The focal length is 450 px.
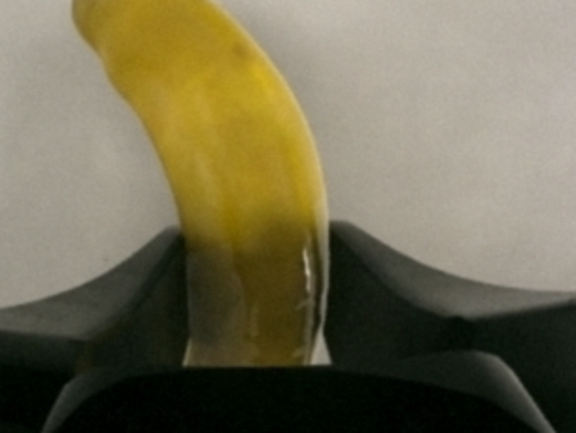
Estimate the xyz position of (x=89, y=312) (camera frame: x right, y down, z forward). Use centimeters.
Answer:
(-2.5, 1.3, 5.4)

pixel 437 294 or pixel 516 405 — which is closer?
pixel 516 405

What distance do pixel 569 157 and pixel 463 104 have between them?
0.166ft

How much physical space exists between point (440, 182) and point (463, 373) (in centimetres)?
15.6

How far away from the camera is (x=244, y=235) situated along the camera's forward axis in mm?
86

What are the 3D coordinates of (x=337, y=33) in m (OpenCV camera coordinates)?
(0.018, -0.064, 0.150)

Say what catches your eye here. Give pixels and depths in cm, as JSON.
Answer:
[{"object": "yellow banana", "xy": [269, 294], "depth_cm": 8.9}]

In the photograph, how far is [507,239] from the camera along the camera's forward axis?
0.17 m

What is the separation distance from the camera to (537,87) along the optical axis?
146mm

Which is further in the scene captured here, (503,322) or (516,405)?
(503,322)

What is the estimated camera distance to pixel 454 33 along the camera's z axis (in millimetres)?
144

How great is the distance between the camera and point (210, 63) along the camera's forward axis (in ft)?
0.26

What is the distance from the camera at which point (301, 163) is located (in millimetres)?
86

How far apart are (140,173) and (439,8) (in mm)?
133

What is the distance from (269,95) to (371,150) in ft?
0.28

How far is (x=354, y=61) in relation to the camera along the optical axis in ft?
0.50

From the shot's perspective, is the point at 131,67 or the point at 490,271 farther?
the point at 490,271

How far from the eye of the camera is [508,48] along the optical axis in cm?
14.3
